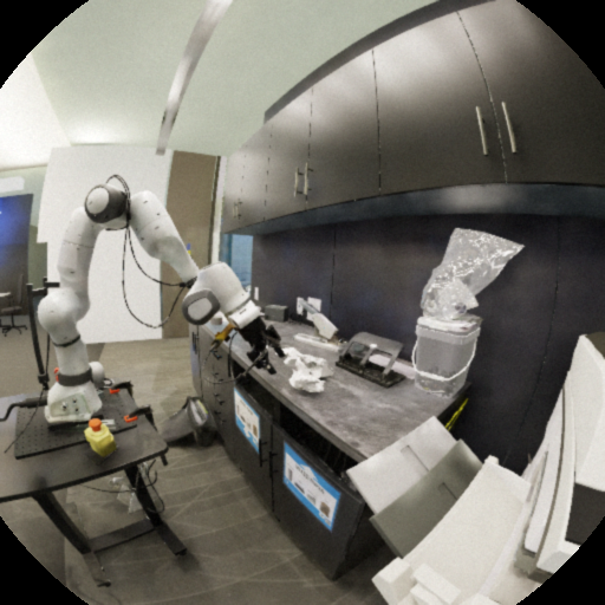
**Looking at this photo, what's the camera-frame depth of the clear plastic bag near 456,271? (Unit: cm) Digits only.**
76.4

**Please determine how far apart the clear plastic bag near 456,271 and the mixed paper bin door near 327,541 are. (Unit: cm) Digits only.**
105.3

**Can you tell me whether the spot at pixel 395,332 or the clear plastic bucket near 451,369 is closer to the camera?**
clear plastic bucket near 451,369

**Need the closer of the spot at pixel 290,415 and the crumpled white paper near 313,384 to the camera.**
crumpled white paper near 313,384

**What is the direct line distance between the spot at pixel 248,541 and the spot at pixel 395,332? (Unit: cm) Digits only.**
125.5

